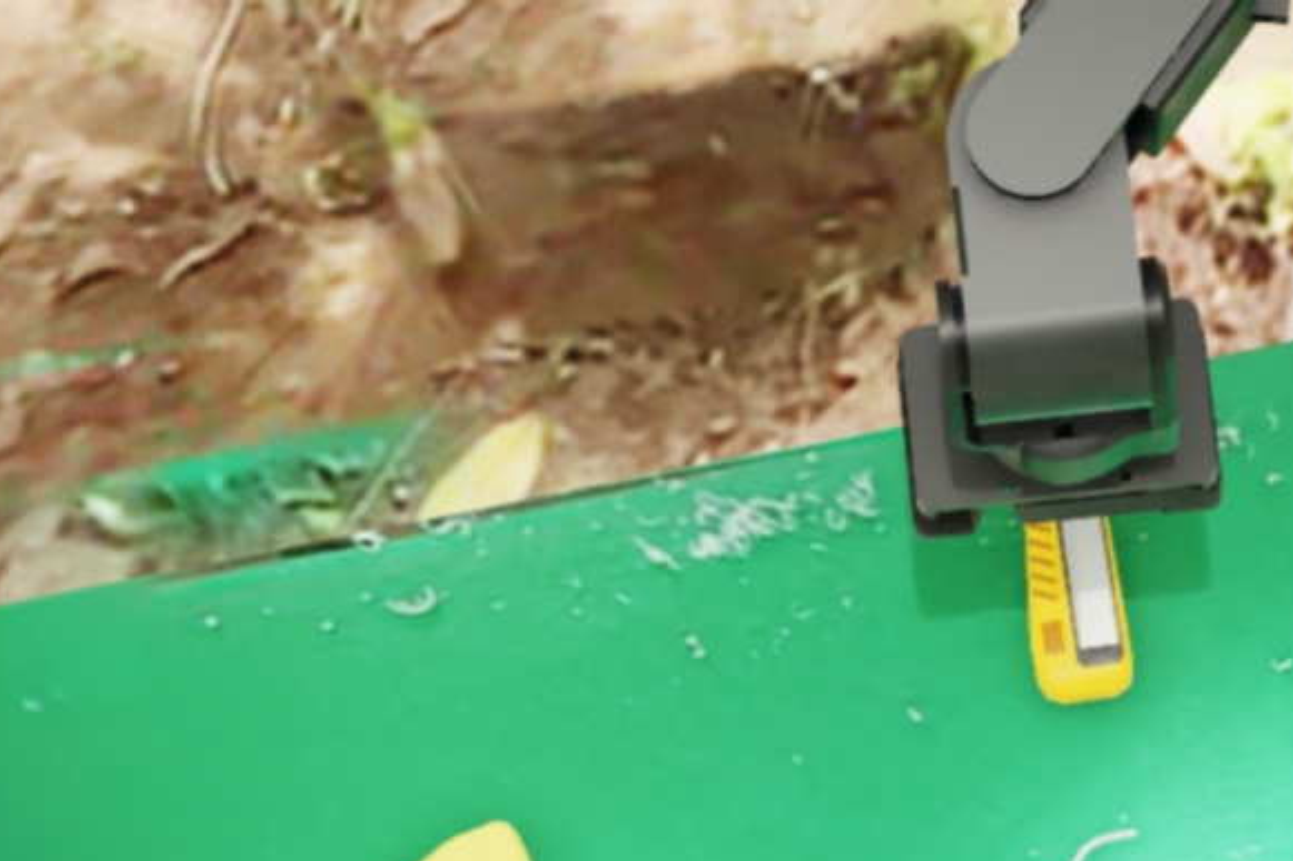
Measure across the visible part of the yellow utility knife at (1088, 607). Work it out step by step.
Real span ≈ 3.3 cm
Endpoints: (1030, 616), (1121, 602)
Span in pixels = √((1121 − 1030)² + (616 − 602)²) = 92 px
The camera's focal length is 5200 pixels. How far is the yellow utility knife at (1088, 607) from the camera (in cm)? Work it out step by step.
Distance from the camera = focal length × real span ÷ span in pixels = 5200 × 3.3 ÷ 92 = 186.5 cm
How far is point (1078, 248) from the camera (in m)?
1.664
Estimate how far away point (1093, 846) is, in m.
1.861
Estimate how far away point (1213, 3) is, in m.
1.673
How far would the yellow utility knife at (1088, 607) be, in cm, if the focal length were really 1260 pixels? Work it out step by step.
Distance from the camera = focal length × real span ÷ span in pixels = 1260 × 3.3 ÷ 92 = 45.2 cm
